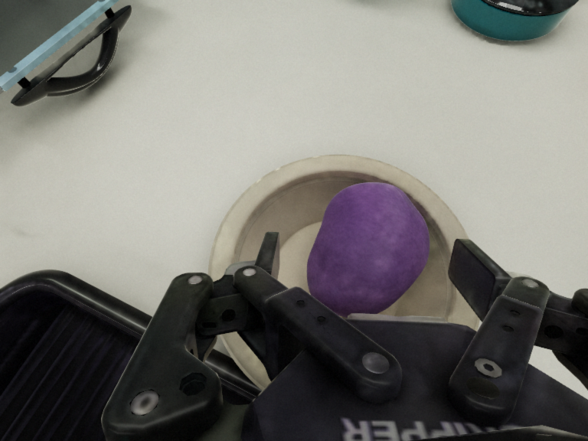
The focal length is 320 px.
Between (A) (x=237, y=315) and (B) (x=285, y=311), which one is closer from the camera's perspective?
(B) (x=285, y=311)

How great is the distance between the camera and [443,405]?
0.07 m

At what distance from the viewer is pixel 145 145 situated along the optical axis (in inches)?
10.79

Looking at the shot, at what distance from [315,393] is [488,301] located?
0.09m

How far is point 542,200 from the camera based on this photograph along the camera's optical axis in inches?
9.60

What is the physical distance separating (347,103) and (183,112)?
148 millimetres

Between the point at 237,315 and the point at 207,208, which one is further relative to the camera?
the point at 207,208

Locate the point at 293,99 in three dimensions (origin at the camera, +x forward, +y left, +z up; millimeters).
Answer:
(292, 0, 111)

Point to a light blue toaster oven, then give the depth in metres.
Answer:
(60, 23), 0.271 metres

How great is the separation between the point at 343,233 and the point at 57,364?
0.20 m

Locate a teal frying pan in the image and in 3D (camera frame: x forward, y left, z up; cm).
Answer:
(534, 27), at (30.0, -22.6, 18.2)

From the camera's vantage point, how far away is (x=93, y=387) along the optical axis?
19.6 cm

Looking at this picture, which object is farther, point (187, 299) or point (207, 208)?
point (207, 208)

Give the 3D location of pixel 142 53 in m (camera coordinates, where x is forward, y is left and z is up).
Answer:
(0.322, 0.152, 0.168)

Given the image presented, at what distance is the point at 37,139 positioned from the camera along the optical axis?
27.9 cm

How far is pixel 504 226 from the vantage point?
23.6 centimetres

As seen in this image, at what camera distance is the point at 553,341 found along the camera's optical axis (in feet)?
0.36

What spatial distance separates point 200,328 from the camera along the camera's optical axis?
0.366ft

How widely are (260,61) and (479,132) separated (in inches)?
8.33

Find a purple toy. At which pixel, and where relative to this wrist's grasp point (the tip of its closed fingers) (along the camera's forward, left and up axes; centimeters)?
[364,220], offset (-1.0, 0.0, 1.1)
